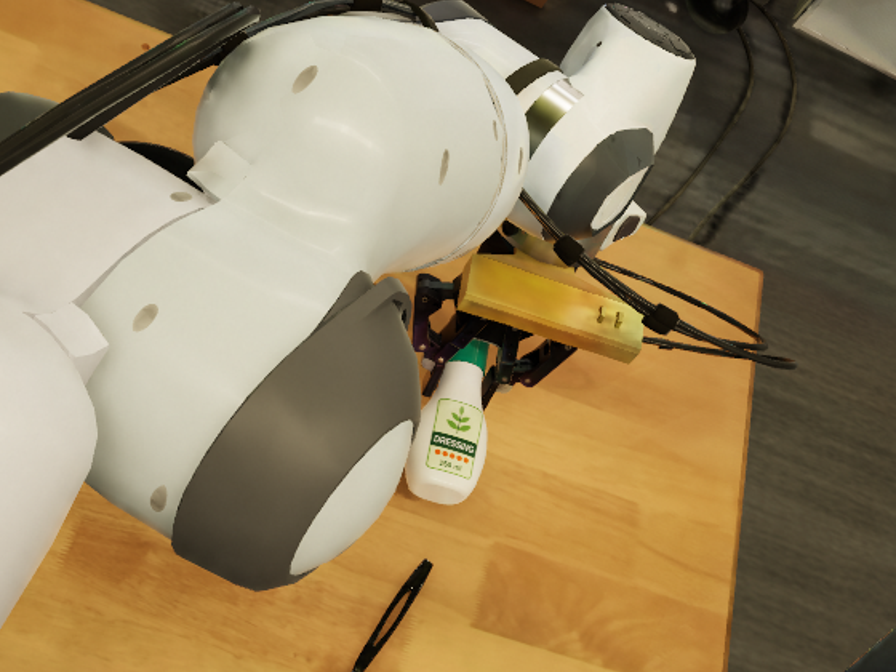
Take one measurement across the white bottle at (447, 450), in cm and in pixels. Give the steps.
Physical size: about 11.5 cm
Edge pixels: (432, 502), (474, 365)
Size in the image = sqrt((474 - 432)^2 + (502 - 365)^2) = 143 px
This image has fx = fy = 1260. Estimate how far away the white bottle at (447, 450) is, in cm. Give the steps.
Distance from the camera = focal length * physical size / size in the image = 1260 * 11.5 / 143 = 101.3 cm
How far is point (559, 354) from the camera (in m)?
0.988
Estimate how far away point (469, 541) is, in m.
1.044
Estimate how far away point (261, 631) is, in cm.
95.0
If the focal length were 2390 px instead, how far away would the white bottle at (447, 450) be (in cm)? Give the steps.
Distance from the camera = focal length * physical size / size in the image = 2390 * 11.5 / 143 = 192.2 cm
